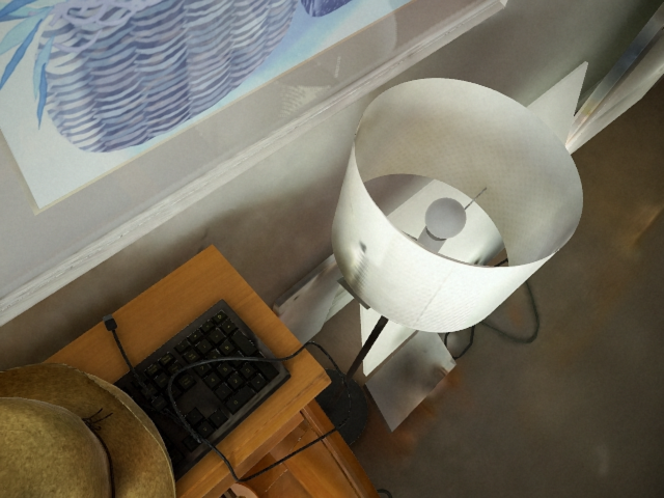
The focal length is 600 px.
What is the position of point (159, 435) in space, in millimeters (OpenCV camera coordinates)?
(-186, 201, 649)

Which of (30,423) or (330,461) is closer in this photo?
(30,423)

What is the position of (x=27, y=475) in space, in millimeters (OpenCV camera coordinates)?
(-270, 201, 535)

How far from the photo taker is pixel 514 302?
7.159ft

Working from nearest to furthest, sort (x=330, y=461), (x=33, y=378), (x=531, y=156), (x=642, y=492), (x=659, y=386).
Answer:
(x=33, y=378)
(x=330, y=461)
(x=531, y=156)
(x=642, y=492)
(x=659, y=386)

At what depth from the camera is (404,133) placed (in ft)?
3.238

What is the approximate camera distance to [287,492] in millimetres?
1080

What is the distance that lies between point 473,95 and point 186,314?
1.769ft

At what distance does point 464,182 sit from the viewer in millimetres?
1066

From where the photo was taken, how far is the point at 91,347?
2.373ft

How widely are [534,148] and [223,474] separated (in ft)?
2.116

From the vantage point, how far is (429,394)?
1.968 m

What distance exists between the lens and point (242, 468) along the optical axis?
2.420 ft

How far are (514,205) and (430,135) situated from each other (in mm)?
183

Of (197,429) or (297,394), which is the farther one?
(297,394)

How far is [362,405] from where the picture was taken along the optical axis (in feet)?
6.202

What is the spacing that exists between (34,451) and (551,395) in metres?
1.830
